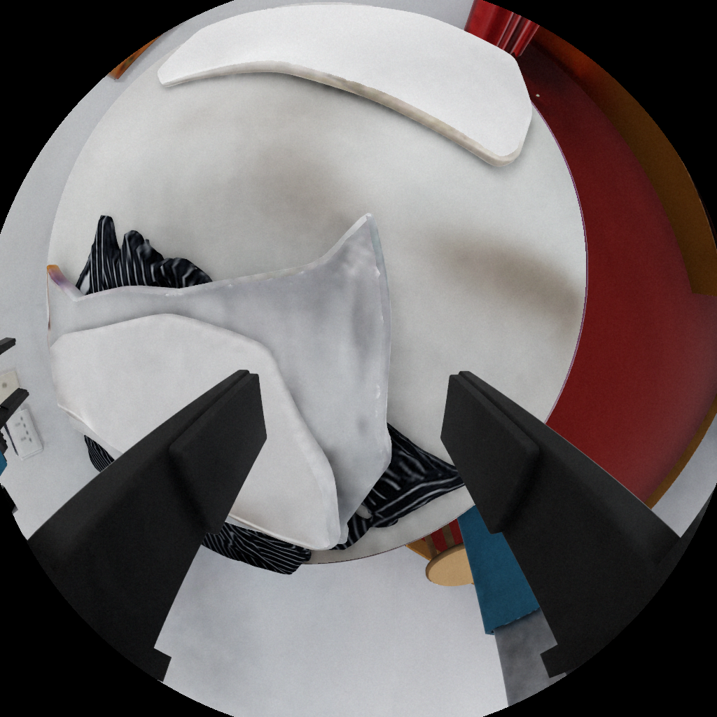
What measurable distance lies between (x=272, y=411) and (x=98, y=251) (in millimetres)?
313

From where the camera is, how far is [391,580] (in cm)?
80.0

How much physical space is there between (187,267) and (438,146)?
23.2 centimetres

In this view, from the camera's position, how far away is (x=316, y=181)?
16.8cm

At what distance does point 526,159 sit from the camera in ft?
0.475

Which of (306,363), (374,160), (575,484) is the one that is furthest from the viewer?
(374,160)

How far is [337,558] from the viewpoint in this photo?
26.4 cm

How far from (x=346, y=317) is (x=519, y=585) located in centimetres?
37.4

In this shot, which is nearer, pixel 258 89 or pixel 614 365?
pixel 258 89

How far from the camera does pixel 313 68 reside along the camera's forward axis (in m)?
0.123

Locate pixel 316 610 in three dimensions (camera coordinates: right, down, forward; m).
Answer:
(-0.123, 0.730, 0.501)

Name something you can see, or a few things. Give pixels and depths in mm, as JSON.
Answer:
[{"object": "folded white cloth", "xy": [296, 308], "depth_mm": 130}]

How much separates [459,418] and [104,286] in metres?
0.358

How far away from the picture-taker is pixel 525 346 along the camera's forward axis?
7.27 inches

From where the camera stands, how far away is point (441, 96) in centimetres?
12.6

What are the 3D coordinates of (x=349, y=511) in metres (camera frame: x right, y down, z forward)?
(-0.008, 0.129, 0.194)

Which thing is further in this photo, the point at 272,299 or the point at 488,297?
the point at 488,297

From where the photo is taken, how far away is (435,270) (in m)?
0.178
